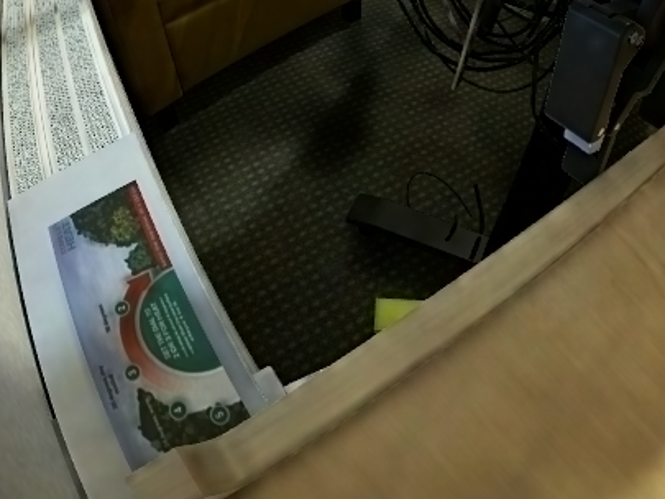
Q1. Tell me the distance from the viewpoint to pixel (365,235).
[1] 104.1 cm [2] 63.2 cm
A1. [1]

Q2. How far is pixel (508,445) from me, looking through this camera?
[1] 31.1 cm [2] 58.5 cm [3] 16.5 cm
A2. [3]

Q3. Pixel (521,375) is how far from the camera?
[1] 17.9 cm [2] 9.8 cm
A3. [1]

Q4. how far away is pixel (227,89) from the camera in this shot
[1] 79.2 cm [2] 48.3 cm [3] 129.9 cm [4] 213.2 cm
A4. [3]

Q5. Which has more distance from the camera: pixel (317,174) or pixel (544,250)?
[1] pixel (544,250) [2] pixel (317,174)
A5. [2]

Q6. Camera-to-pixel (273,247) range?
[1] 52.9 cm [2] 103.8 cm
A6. [2]

